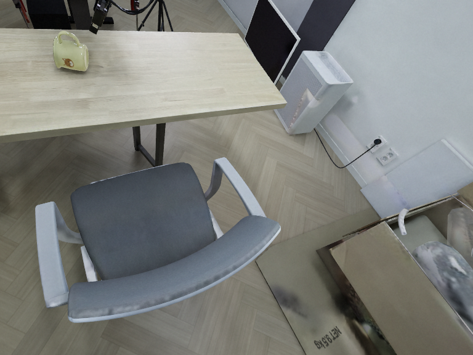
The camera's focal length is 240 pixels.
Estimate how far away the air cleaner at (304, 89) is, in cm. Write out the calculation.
Actual size ~ 40.6 cm
Endpoints: (288, 75), (328, 111)
Size in the image = sqrt((328 - 288)**2 + (111 - 75)**2) = 54 px
Distance = focal length * actual size / size in the image = 240 * 40.6 / 54 = 180.4 cm
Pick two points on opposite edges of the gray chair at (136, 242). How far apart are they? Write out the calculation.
Actual size ~ 58.1 cm
Endpoints: (39, 266), (263, 212)
Size in the image = sqrt((263 - 39)**2 + (266 - 212)**2) = 230 px
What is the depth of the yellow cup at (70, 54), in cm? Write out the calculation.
Actual size ~ 10.9 cm
Endpoints: (69, 68), (73, 34)
Size in the image = sqrt((73 - 69)**2 + (68 - 34)**2) = 34 px
Distance = focal length * actual size / size in the image = 240 * 10.9 / 34 = 76.9 cm
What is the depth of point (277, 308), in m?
1.22
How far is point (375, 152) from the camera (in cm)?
166.9
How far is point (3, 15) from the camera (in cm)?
193.4
